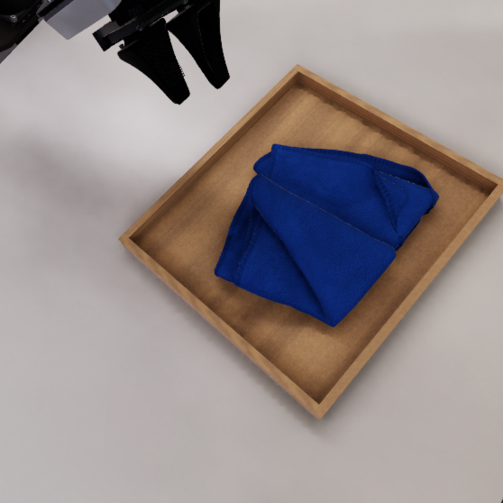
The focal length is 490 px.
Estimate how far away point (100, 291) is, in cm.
50.9
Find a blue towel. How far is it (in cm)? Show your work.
Location: (331, 254)
Endpoints: (245, 193), (395, 256)
Size in the image = √((395 − 245)² + (256 − 193)²) = 163 px
Physical size ≈ 14.9 cm
Distance from the camera = focal length × physical size ÷ size in the image = 490 × 14.9 ÷ 163 = 44.8 cm
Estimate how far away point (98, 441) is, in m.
0.448
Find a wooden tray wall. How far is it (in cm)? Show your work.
Location: (379, 116)
Endpoints: (298, 74), (496, 185)
Size in the image = √((496 − 298)² + (185 − 74)²) = 227 px
Physical size ≈ 24.2 cm
Distance from the camera = focal length × physical size ÷ size in the image = 490 × 24.2 ÷ 227 = 52.2 cm
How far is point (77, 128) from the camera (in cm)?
60.5
